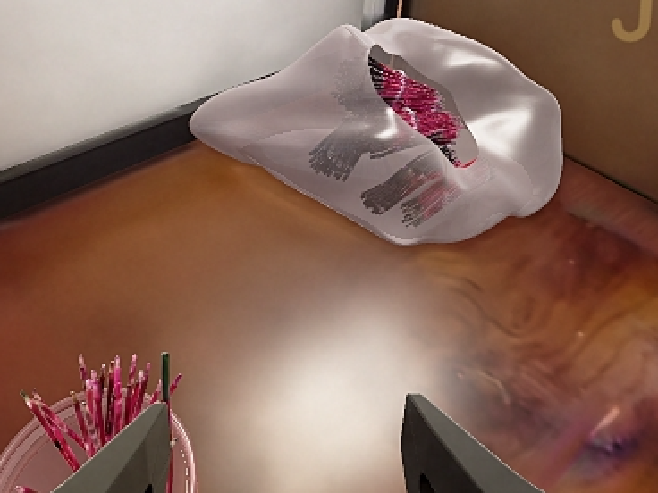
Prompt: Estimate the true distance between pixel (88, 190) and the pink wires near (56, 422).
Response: 235 millimeters

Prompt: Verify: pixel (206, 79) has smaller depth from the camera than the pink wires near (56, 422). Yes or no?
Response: No

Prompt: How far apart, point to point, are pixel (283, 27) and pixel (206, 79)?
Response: 76 millimeters

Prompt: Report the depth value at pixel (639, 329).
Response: 321 millimeters

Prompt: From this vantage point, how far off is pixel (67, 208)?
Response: 351 millimeters

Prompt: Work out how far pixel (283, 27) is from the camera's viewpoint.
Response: 415 millimeters

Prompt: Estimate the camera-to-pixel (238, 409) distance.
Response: 268 millimeters

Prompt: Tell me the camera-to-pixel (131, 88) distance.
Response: 360 millimeters

